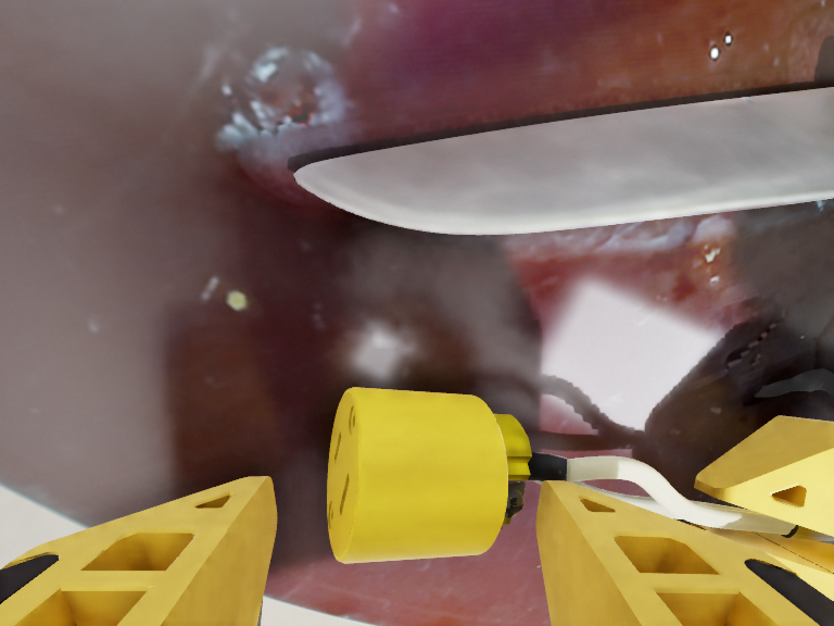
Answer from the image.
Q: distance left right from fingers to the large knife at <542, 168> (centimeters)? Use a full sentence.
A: In the left-right direction, the large knife at <542, 168> is displaced from the claw by 2.6 cm to the right.
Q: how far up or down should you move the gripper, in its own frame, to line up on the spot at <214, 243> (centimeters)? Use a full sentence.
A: In the gripper's own frame, the vertical correction needed to align with the spot at <214, 243> is 4.8 cm up.
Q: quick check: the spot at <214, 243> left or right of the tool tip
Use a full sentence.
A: To reach the spot at <214, 243>, the hand has to go left.
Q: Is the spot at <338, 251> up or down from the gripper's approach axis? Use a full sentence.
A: To aim directly at the spot at <338, 251>, the end effector must shift, in its own frame, up.
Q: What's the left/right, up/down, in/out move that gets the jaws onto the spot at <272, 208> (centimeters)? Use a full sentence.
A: Reaching the spot at <272, 208> means the fingers travel 2.7 cm to the left, 5.4 cm up and 2.1 cm forward.
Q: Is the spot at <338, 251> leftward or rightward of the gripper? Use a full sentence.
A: The lateral correction needed for the spot at <338, 251> is to the left.
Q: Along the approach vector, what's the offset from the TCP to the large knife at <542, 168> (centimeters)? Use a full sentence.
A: Projected onto the approach axis, the distance from the fingertips to the large knife at <542, 168> comes to 2.3 cm.
